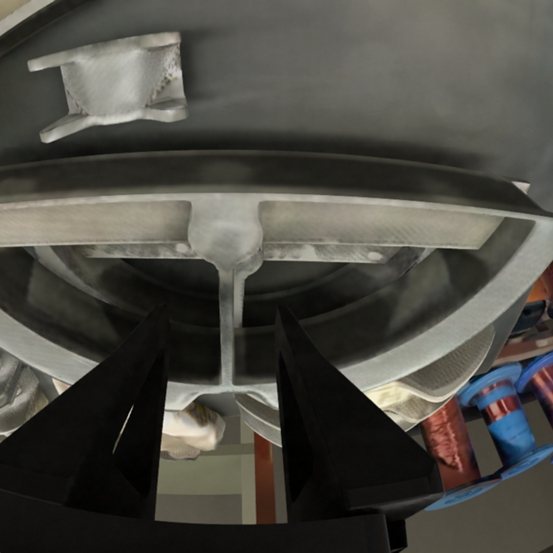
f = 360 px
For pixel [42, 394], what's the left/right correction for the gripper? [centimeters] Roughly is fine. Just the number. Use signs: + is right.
-18
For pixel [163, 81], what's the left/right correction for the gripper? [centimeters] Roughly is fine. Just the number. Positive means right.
-2
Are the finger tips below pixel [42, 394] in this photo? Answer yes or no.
no
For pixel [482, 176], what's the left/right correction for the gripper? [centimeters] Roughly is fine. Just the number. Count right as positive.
+10
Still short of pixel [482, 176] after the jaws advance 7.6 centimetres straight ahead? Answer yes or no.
no
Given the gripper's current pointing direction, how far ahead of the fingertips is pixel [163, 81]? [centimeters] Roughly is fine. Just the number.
5
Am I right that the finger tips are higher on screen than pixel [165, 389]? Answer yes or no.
yes
